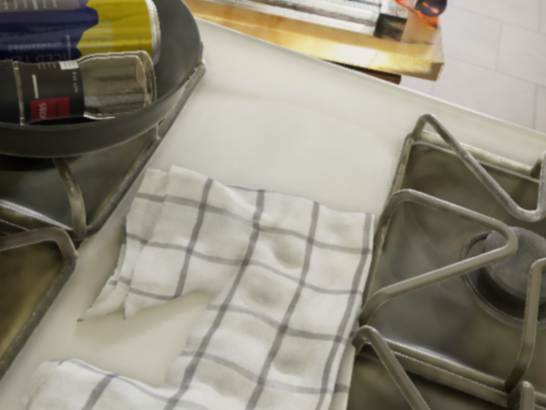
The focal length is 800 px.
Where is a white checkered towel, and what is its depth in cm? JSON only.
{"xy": [260, 313], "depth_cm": 49.7}
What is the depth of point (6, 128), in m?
0.465
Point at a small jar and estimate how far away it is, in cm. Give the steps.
Pixel: (74, 80)
Opposite edges: (17, 94), (155, 81)
Size in the image = √((155 - 17)² + (94 - 81)²) = 139 px
Actual size ≈ 8.5 cm
Depth = focal length × actual size / size in the image = 800 × 8.5 / 139 = 48.9 cm
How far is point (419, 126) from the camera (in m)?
0.649
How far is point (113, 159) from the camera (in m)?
0.599
